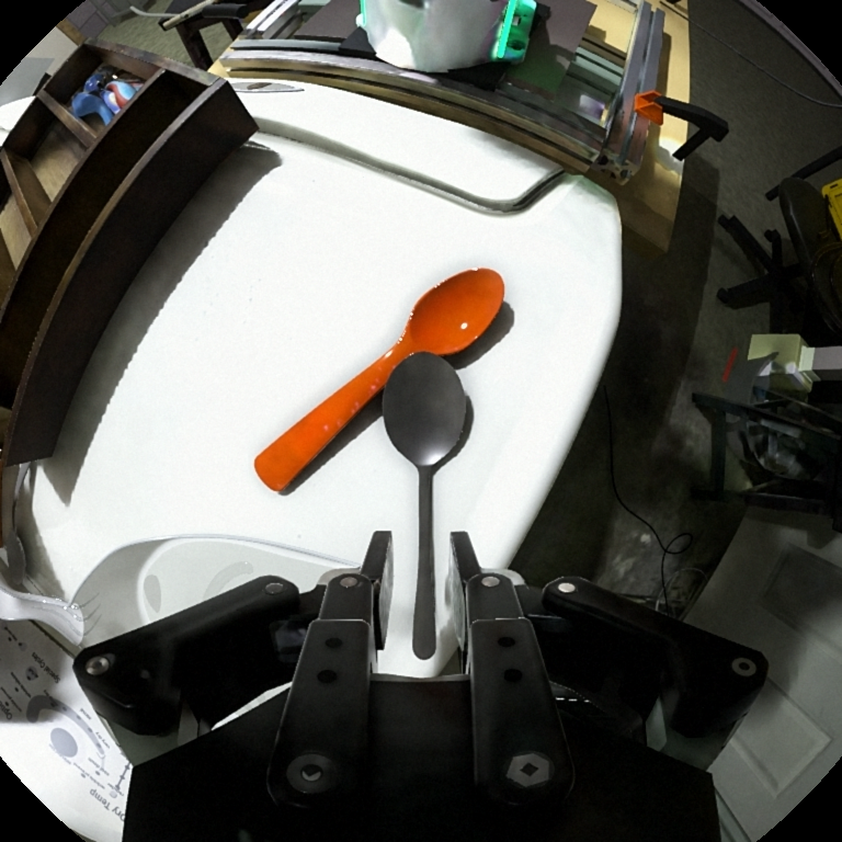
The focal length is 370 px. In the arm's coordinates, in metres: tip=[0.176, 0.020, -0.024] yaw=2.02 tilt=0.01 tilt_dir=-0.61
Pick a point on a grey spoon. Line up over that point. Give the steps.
Grey spoon: pixel (412, 386)
Where the gripper would land: (421, 509)
Offset right in the image ≈ -0.004 m
Offset up in the image ≈ 0.062 m
Image right, in the arm's axes = (cos(yaw), sin(yaw)) = (cos(2.02), sin(2.02)) = (-0.434, 0.901)
Image up, in the arm's axes = (-sin(yaw), cos(yaw)) = (-0.901, -0.434)
Move = offset right × image right + offset up × image up = -0.004 × (-0.434, 0.901) + 0.062 × (-0.901, -0.434) = (-0.054, -0.031) m
Goal = tip + move = (0.176, 0.020) + (-0.054, -0.031) = (0.122, -0.011) m
Length of the move = √((-0.054)² + (-0.031)²) = 0.062 m
Lined up to begin with (within 0.02 m)? 0.062 ≥ 0.02, so no
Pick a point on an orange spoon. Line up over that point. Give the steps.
Orange spoon: pixel (456, 300)
Where the gripper would land: (421, 509)
Offset right in the image ≈ 0.017 m
Offset up in the image ≈ 0.104 m
Image right, in the arm's axes = (cos(yaw), sin(yaw)) = (cos(2.02), sin(2.02)) = (-0.434, 0.901)
Image up, in the arm's axes = (-sin(yaw), cos(yaw)) = (-0.901, -0.434)
Move = offset right × image right + offset up × image up = 0.017 × (-0.434, 0.901) + 0.104 × (-0.901, -0.434) = (-0.101, -0.030) m
Goal = tip + move = (0.176, 0.020) + (-0.101, -0.030) = (0.075, -0.010) m
Length of the move = √((-0.101)² + (-0.030)²) = 0.105 m
Lined up to begin with (within 0.02 m)? 0.105 ≥ 0.02, so no
